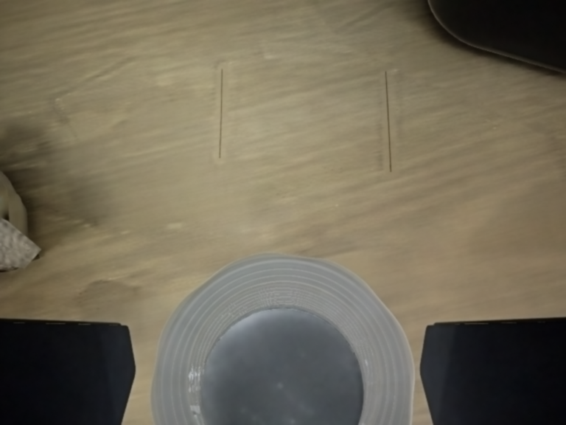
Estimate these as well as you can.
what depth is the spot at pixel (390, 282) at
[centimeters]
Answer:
29.4
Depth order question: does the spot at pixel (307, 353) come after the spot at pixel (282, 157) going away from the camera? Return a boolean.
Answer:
False
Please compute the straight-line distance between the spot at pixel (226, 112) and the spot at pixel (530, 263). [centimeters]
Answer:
17.2
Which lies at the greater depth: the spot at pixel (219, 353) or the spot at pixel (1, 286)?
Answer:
spot at pixel (1, 286)
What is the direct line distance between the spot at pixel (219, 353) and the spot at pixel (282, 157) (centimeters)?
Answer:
21.9
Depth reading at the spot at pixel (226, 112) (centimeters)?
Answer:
31.6
